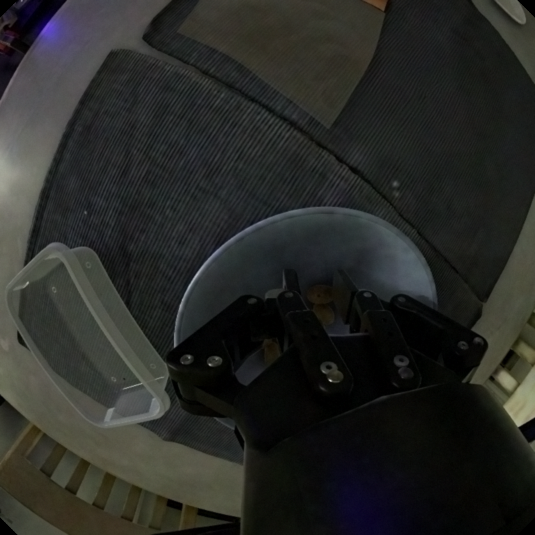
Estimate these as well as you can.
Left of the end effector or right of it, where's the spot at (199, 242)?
left
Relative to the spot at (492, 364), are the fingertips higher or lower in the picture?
Higher
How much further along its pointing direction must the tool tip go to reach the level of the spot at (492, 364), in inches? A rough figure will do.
1
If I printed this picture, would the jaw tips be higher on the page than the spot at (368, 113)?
Nope
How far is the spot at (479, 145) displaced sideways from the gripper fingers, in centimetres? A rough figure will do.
right by 18
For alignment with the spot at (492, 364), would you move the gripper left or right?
right
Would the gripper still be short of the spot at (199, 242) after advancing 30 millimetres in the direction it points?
Nope
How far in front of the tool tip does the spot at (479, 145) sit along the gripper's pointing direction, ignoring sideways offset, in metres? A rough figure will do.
0.04
